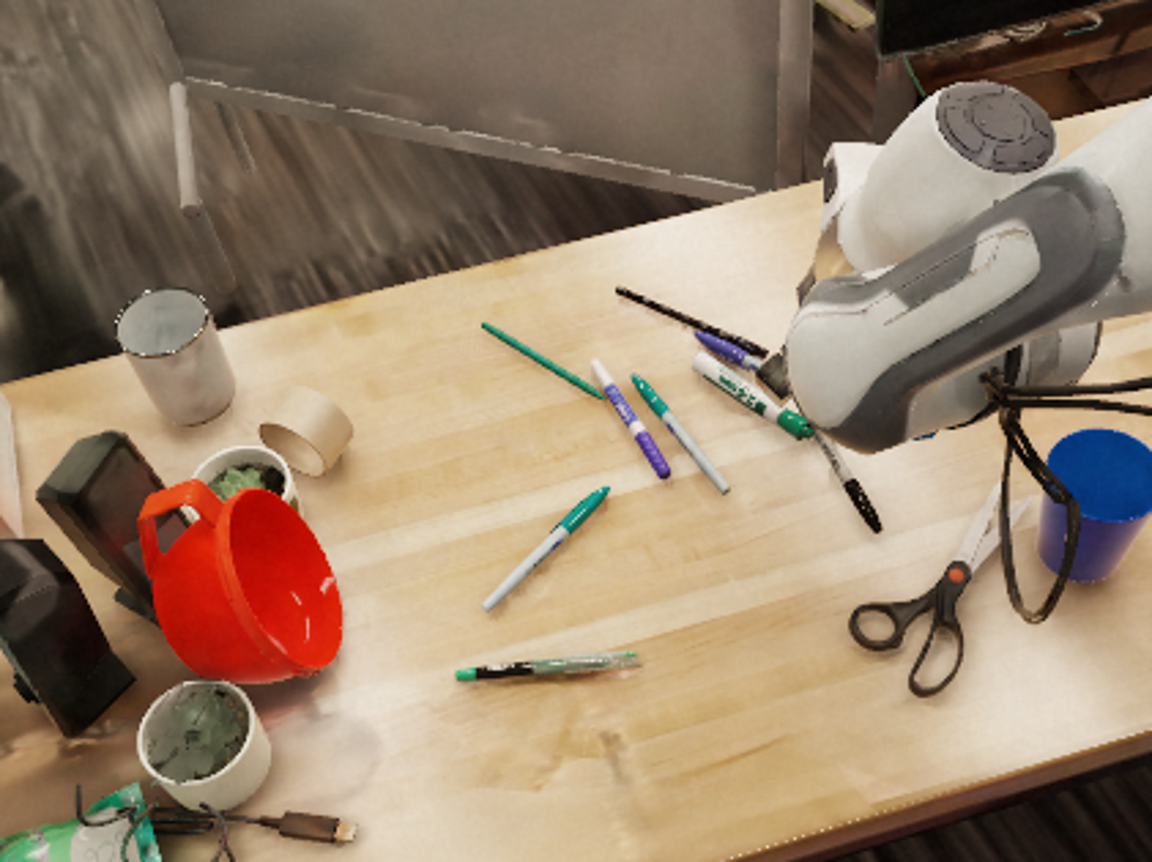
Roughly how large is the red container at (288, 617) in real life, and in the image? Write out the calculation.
True size: about 12.6 cm
Edges: (222, 503), (267, 681)
Apparent size = sqrt((267 - 222)^2 + (681 - 503)^2) = 184 px
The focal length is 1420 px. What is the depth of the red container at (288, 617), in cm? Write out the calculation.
Depth = focal length * true size / apparent size = 1420 * 12.6 / 184 = 97.2 cm
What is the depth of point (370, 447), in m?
1.168
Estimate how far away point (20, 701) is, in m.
1.054
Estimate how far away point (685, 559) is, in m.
1.087
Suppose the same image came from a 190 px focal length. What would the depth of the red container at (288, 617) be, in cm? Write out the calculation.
Depth = focal length * true size / apparent size = 190 * 12.6 / 184 = 13.0 cm
